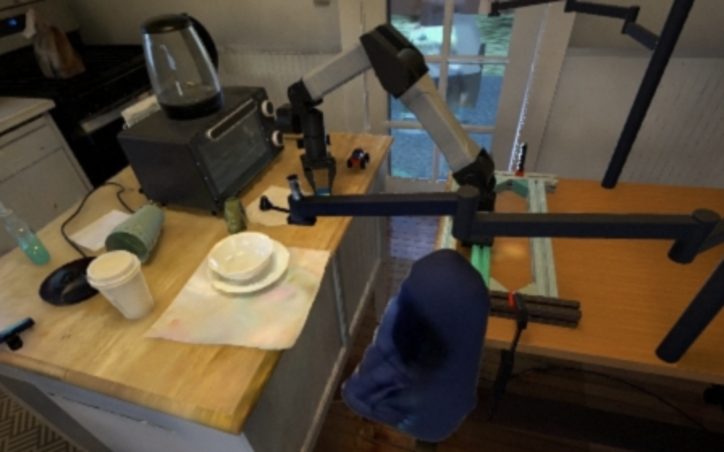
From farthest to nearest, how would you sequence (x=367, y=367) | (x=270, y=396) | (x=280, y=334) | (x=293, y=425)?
1. (x=293, y=425)
2. (x=270, y=396)
3. (x=280, y=334)
4. (x=367, y=367)

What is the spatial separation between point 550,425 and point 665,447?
0.338 meters

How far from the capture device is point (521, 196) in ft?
3.620

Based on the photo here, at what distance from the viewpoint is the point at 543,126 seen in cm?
214.9

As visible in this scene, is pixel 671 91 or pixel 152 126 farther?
pixel 671 91

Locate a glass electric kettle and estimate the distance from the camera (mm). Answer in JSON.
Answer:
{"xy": [185, 54], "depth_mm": 943}

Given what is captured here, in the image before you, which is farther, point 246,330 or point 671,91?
point 671,91

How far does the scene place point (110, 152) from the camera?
212.5 cm

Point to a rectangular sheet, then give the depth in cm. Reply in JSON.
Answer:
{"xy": [280, 317], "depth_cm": 73.8}

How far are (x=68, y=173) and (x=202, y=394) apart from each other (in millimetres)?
1893

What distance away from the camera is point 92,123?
6.560 ft

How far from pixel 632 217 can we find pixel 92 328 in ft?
2.923

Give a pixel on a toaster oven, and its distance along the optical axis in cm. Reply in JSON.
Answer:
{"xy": [194, 179], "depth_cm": 96.5}

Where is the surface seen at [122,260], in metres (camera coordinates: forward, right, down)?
(0.717, -0.441, 0.070)

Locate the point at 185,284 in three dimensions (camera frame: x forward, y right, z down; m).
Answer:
(0.831, -0.379, 0.133)

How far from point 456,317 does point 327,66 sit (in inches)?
24.79

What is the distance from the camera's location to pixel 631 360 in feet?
2.220

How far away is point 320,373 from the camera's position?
103.6 cm

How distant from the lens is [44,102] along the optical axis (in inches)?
72.40

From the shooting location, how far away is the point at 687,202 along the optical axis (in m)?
1.044
